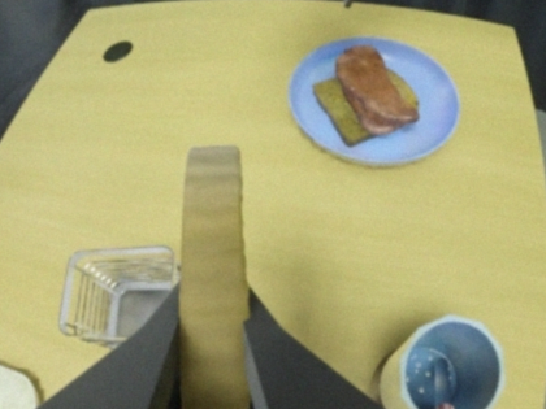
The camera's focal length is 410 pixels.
- Where along the depth axis is the wire container at 122,325, counting from the camera?
- 40.2 centimeters
- Where along the depth axis is pixel 37,103, counting from the camera?
- 60.8 centimeters
- Where along the depth axis is the steak at 354,64, counting from the camera?
- 48.1 centimeters
- Where along the depth axis is the brown meat slice at 376,126, counting from the camera?
- 45.2 centimeters
